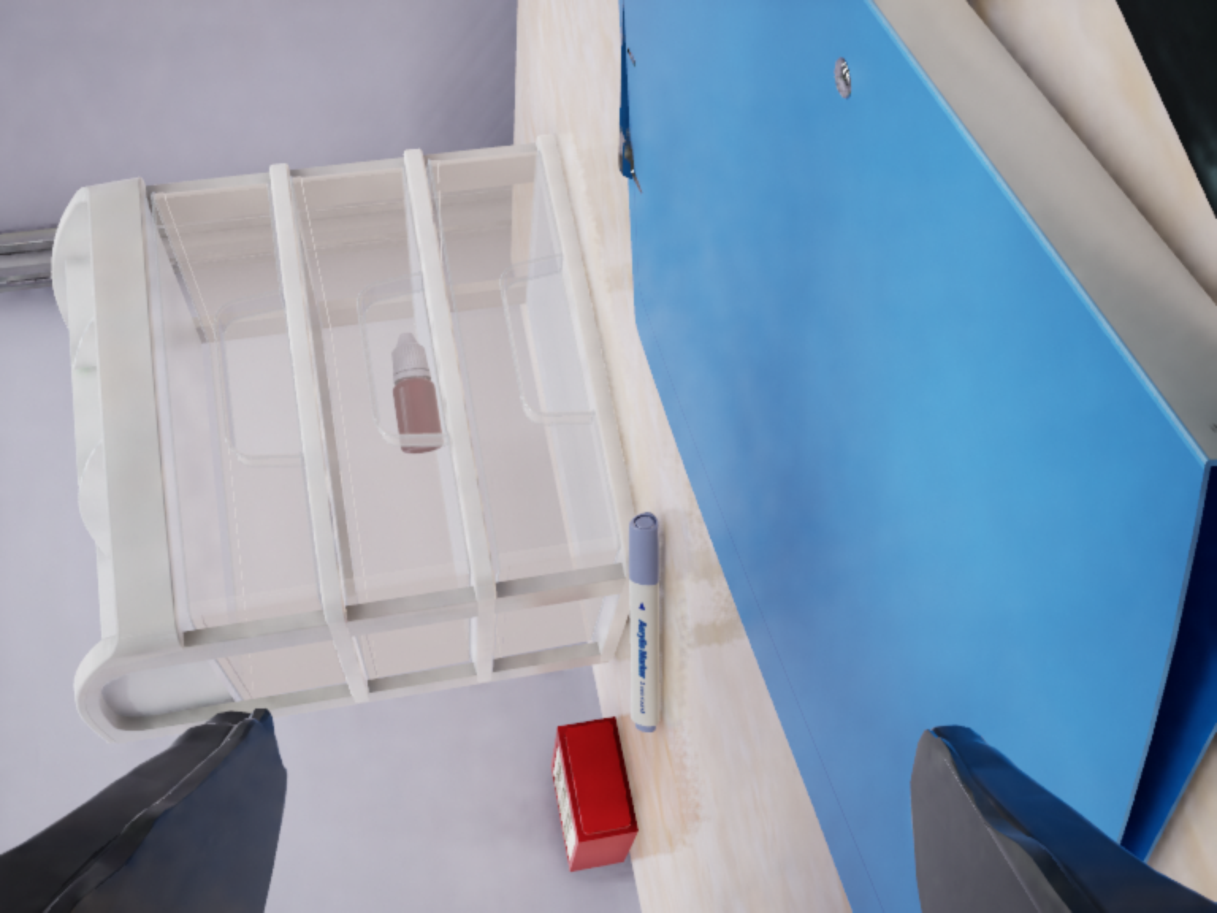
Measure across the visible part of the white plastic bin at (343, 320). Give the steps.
Actual span ~ 24.7 cm
Opposite edges: (77, 465), (613, 409)
Span in the image = sqrt((613 - 77)**2 + (465 - 409)**2) = 539 px
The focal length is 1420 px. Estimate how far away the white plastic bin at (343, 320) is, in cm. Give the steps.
Distance = focal length * actual span / span in the image = 1420 * 24.7 / 539 = 65.1 cm
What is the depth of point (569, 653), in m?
0.751
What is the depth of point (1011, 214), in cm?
18.3
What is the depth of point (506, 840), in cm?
86.3
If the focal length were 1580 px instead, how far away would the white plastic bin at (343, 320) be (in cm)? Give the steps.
Distance = focal length * actual span / span in the image = 1580 * 24.7 / 539 = 72.4 cm
